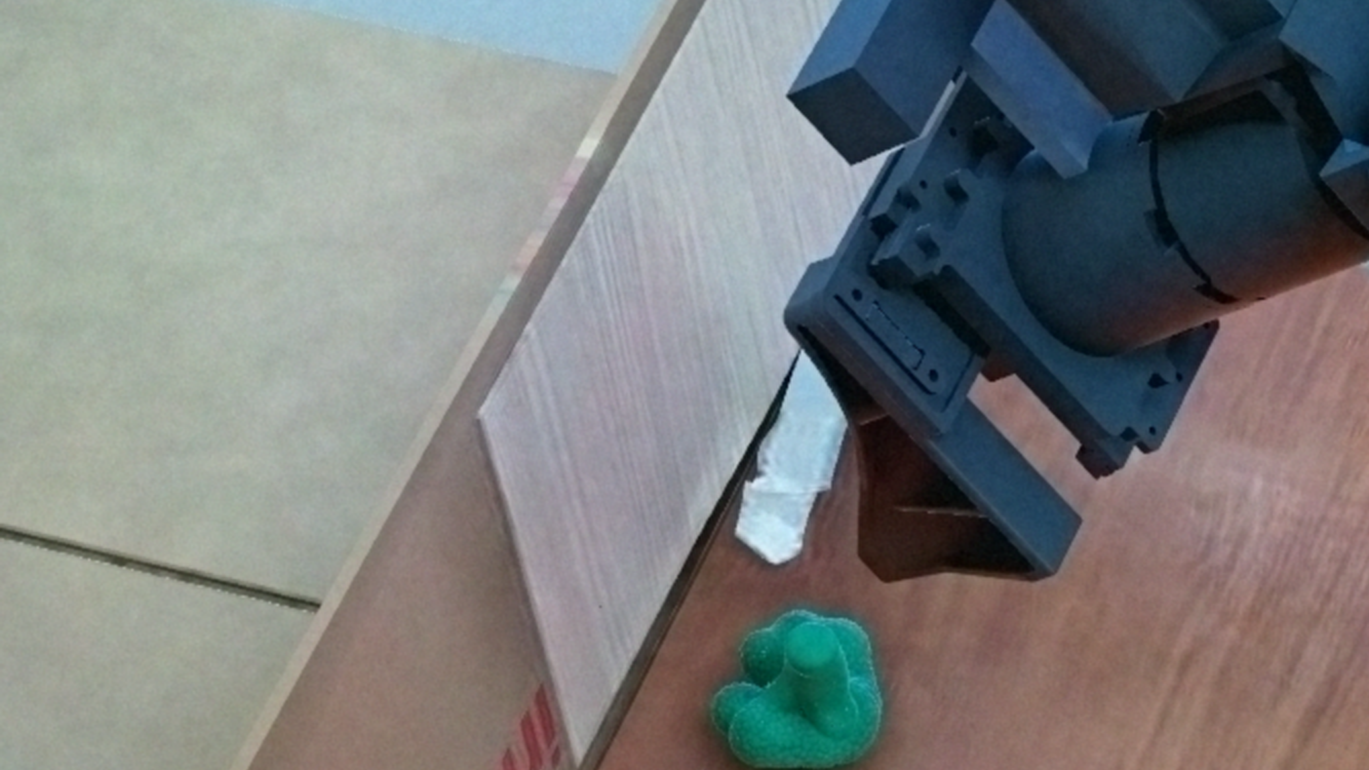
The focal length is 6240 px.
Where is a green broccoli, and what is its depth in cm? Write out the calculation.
Location: (813, 684)
Edge pixels: (720, 689), (877, 689)
Apparent span = 877 - 720 = 157 px
Actual span ≈ 4.7 cm
Depth = focal length · actual span / apparent span = 6240 · 4.7 / 157 = 186.8 cm
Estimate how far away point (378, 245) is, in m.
2.06
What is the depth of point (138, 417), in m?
2.01
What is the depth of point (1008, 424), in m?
1.97
